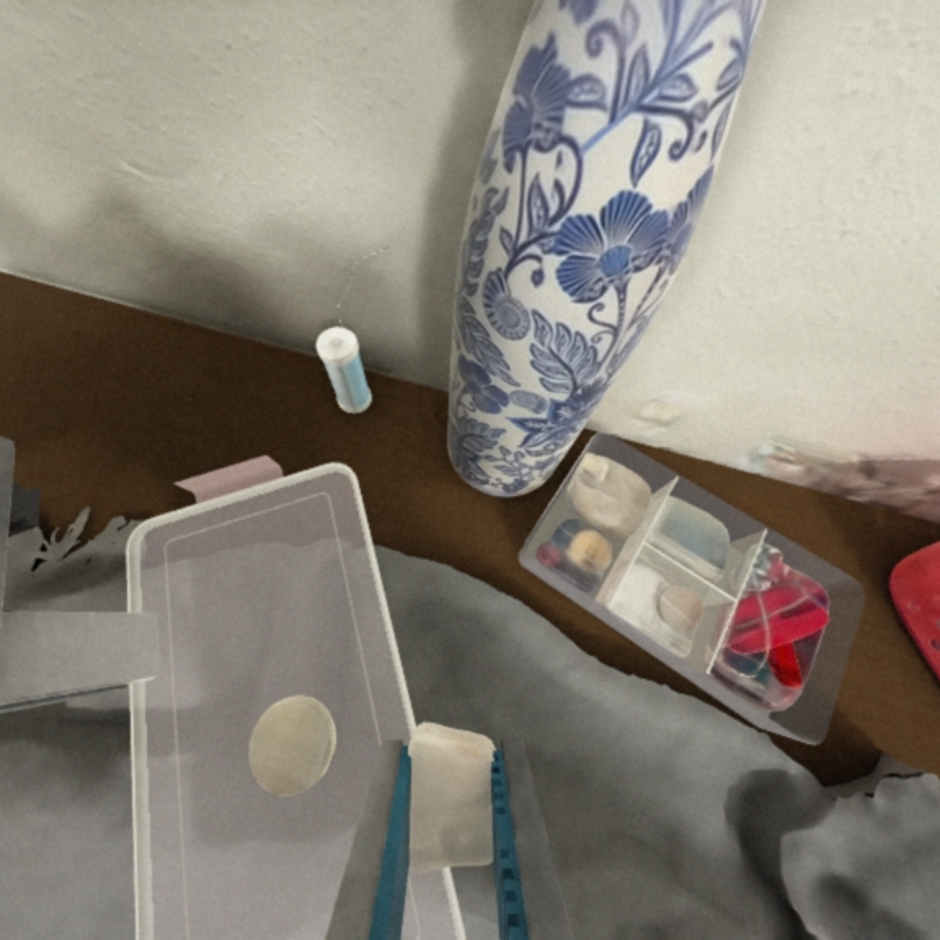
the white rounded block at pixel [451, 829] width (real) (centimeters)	2.0
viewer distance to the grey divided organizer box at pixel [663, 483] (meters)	0.264
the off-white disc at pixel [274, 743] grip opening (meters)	0.028
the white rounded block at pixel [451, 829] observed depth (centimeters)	10.6
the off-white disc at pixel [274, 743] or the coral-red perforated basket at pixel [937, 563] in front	off-white disc
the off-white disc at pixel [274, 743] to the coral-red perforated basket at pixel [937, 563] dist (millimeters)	336
